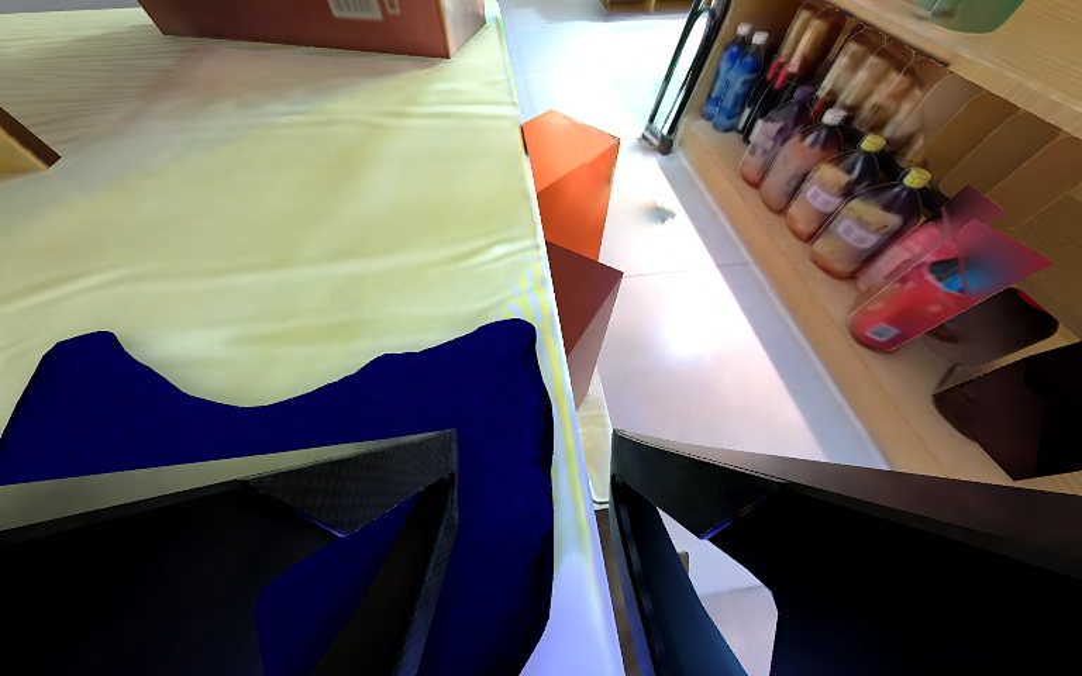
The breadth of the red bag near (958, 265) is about 9.5 cm.
